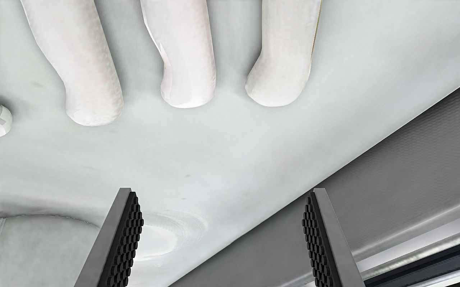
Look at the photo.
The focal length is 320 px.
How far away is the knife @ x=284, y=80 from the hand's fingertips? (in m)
approx. 0.082 m
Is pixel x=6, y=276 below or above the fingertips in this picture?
below
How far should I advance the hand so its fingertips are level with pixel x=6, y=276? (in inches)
approx. 1.8 in
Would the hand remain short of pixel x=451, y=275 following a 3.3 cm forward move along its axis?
yes
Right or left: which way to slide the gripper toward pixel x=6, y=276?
left
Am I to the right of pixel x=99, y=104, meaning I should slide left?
yes
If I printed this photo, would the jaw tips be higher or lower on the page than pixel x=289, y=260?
higher
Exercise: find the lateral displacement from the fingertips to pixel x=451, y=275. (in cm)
23.4 cm right
